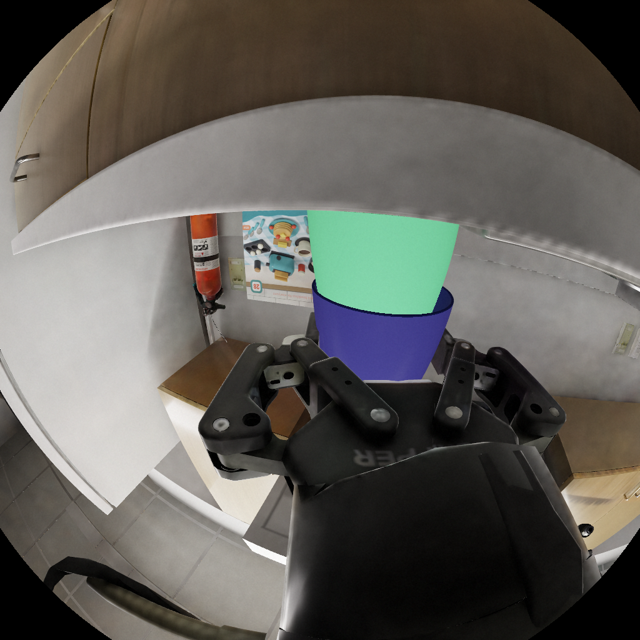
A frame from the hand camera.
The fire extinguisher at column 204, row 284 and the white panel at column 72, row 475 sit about 752 millimeters from each other.
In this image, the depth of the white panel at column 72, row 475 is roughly 418 millimeters.
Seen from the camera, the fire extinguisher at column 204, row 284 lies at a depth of 775 millimeters.
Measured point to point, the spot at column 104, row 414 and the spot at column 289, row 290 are 668 millimeters apart.
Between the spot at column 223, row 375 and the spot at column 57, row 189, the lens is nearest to the spot at column 57, row 189.
